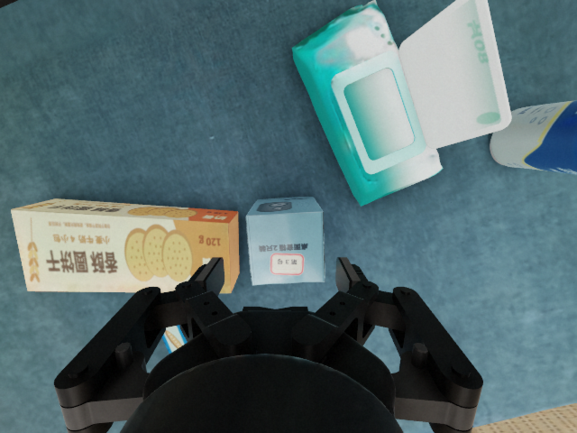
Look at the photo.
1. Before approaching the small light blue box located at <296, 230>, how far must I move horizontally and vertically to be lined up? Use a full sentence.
The offset is 13 mm to the right and 15 mm up.
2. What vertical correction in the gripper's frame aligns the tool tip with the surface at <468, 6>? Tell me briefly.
Move the gripper 189 mm up.
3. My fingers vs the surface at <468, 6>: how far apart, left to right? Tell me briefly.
Probably 141 mm to the right.
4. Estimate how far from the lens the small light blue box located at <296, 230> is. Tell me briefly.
Close to 218 mm.
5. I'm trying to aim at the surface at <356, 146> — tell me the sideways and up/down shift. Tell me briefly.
Move 78 mm to the right and 91 mm up.
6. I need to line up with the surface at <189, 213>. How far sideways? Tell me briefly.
Probably 107 mm to the left.
